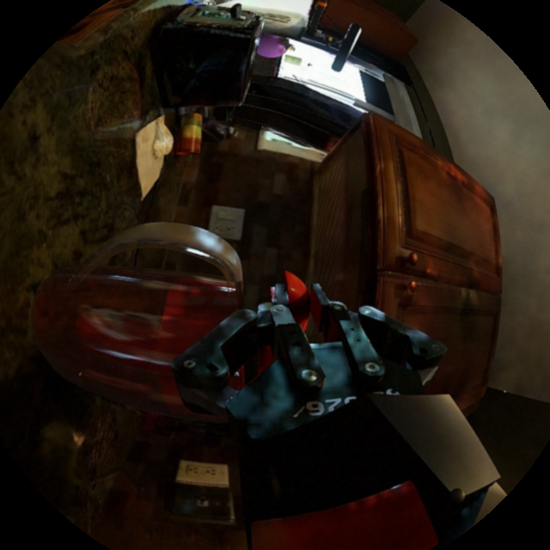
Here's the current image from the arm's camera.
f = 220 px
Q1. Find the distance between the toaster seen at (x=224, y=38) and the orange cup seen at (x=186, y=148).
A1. around 356 mm

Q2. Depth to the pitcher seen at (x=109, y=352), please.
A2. around 139 mm

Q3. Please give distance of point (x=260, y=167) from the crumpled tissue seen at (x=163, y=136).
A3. around 444 mm

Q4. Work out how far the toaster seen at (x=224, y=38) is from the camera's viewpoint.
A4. around 210 mm

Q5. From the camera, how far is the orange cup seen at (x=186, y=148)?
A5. around 523 mm

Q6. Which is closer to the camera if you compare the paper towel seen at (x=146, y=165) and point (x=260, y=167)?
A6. the paper towel seen at (x=146, y=165)

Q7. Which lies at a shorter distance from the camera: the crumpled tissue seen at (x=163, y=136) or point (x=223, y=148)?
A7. the crumpled tissue seen at (x=163, y=136)

